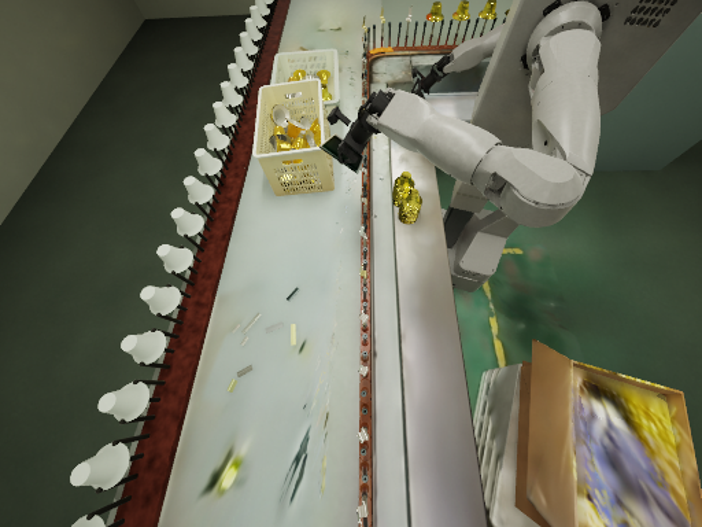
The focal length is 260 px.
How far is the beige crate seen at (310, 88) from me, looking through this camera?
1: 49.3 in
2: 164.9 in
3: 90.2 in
1
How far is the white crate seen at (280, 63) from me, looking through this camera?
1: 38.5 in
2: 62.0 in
2
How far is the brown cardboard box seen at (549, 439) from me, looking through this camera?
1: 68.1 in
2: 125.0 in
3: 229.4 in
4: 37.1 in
4
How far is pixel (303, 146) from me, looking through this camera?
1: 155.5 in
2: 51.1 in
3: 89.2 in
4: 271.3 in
2
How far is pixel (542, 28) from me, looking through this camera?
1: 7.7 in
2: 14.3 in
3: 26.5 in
3
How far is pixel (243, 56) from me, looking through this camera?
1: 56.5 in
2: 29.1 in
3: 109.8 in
1
